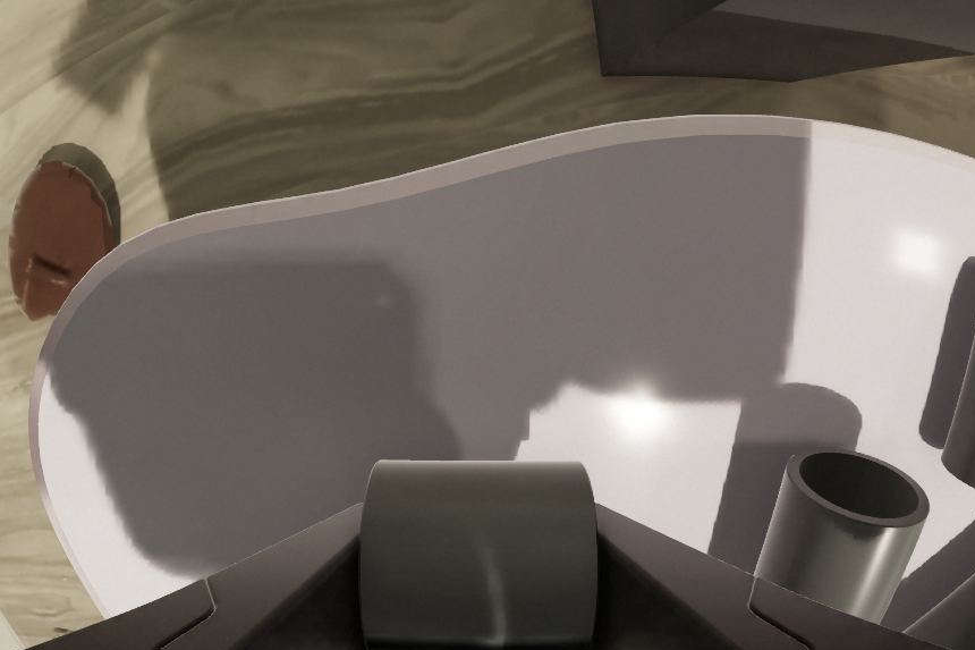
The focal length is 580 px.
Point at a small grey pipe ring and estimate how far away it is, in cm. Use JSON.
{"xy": [488, 534], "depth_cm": 6.6}
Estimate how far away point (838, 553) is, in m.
0.084
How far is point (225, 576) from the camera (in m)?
0.051
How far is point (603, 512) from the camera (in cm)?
7.7
